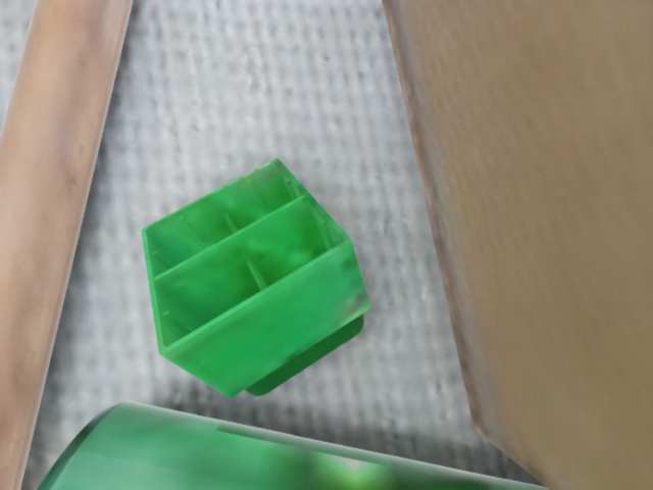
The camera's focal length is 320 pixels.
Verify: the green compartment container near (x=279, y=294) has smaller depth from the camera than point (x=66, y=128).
yes
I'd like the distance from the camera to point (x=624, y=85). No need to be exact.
0.07 meters
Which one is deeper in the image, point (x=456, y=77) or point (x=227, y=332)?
point (x=456, y=77)
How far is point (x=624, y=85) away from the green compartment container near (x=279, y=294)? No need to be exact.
0.10 meters
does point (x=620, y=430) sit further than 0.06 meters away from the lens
yes
